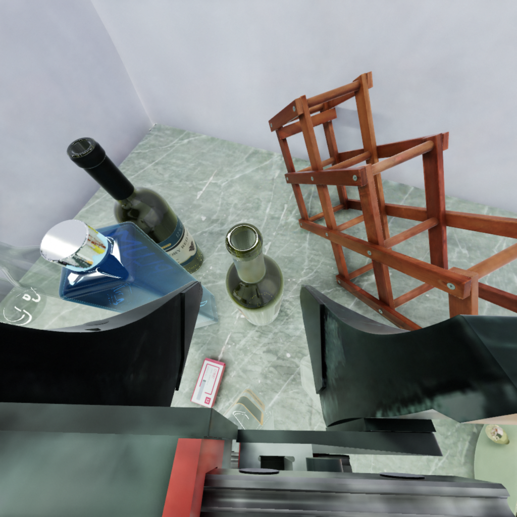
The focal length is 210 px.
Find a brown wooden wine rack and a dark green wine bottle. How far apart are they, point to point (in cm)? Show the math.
Brown wooden wine rack: pixel (462, 288), depth ≈ 18.9 cm
Dark green wine bottle: pixel (258, 283), depth ≈ 22.2 cm
Difference in the image plane ≈ 18.5 cm
Depth difference = 22.2 - 18.9 = 3.3 cm
Straight-line distance = sqrt(difference in the image plane^2 + depth difference^2) = sqrt(18.5^2 + 3.3^2) = 18.8 cm
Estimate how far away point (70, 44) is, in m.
0.459
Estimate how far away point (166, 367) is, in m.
0.103
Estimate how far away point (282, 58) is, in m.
0.411
